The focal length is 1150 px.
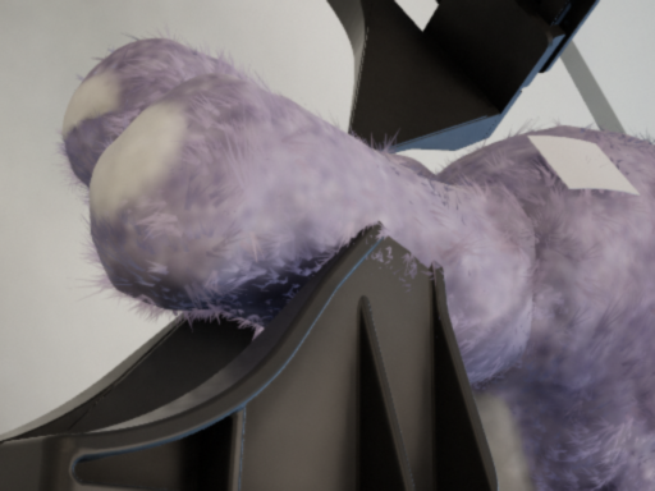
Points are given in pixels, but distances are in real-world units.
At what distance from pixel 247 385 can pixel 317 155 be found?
0.205 feet

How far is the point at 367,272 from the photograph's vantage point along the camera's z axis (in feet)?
0.810

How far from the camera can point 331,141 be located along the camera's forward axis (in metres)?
0.252

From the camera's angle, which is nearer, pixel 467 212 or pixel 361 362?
pixel 361 362

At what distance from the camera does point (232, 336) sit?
0.921 feet

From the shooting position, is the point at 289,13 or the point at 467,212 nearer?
the point at 467,212

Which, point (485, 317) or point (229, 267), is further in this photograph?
point (485, 317)

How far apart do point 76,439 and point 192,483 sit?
0.118 ft

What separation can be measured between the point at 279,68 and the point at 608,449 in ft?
1.420

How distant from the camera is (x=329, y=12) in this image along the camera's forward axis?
747 mm

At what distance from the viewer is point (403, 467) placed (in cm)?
22.3

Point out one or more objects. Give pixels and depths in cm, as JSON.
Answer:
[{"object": "purple rabbit doll", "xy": [289, 184], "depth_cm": 24.0}]

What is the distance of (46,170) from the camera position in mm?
530

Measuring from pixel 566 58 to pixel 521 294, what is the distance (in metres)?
0.838

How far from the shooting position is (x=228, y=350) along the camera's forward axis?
279 mm

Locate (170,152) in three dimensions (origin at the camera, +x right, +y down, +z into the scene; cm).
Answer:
(-3.3, -1.9, 24.0)

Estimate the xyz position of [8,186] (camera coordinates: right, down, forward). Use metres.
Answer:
(-0.142, -0.027, 0.511)

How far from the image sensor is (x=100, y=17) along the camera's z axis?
580mm
